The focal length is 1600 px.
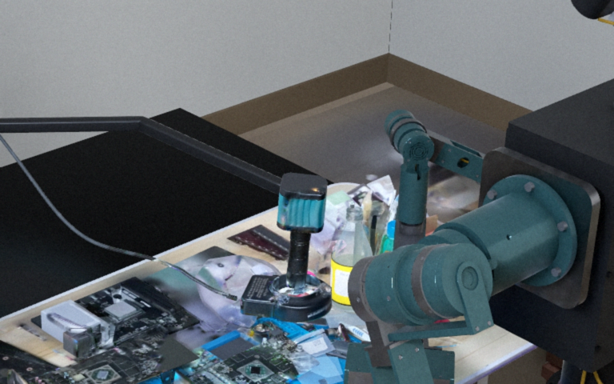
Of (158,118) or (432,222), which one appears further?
(158,118)

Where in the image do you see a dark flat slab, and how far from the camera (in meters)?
[277, 246], 2.738 meters

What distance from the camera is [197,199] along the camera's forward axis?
2.96 metres

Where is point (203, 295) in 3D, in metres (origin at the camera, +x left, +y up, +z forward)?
(0.163, -0.163, 2.528)

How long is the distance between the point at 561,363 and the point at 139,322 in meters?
0.99

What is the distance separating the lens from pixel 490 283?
1.65m

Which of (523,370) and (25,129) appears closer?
(25,129)

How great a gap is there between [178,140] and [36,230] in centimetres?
70.7

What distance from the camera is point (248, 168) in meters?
2.15

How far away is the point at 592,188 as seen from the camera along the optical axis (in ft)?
5.74

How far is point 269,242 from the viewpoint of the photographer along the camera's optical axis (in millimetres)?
2752

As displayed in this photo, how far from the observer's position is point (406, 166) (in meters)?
2.21

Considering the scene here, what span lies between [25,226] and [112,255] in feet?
0.62

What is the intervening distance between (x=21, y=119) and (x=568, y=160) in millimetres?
804

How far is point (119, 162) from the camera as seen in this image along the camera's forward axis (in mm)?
3084

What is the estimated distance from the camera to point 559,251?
1.78 m

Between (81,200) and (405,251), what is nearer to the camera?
(405,251)

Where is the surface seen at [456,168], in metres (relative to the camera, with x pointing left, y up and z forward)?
(-0.212, 0.033, 2.267)

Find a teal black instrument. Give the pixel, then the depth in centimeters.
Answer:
(261, 293), 217.2 centimeters
